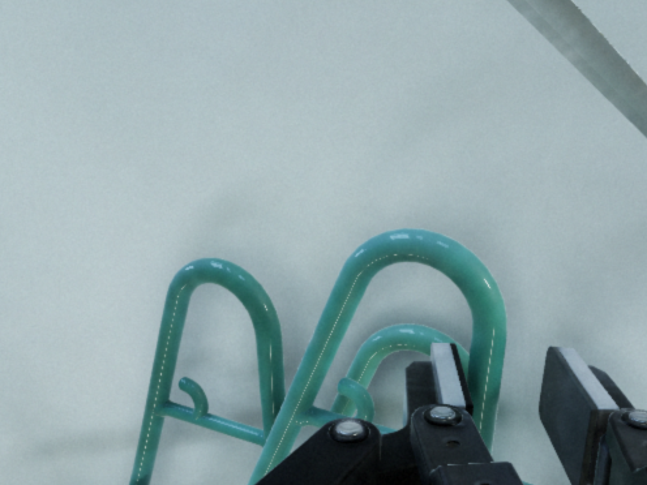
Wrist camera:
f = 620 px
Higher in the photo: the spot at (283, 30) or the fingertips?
The spot at (283, 30) is higher in the photo.
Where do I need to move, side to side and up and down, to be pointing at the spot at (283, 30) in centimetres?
Adjust 5.9 cm to the left and 9.0 cm up.
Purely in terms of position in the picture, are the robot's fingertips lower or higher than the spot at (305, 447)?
In the picture, the robot's fingertips appear higher than the spot at (305, 447).
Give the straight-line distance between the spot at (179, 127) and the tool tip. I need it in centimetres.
That's about 13.6 cm.
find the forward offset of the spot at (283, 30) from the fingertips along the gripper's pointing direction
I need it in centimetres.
It's 5.1 cm.
